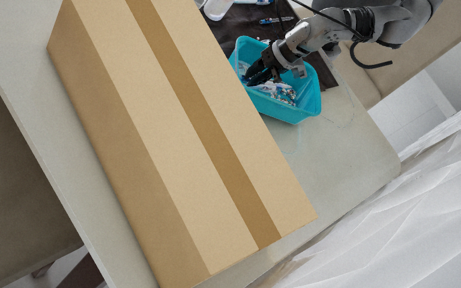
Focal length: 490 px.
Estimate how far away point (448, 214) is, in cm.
44.6
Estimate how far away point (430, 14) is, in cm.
100.1
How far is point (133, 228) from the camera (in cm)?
76.2
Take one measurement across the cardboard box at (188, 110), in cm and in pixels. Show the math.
Real size ≈ 26.7 cm
Endpoints: (99, 159), (240, 82)
Apparent size = √((240 - 99)² + (159 - 82)²) = 161 px
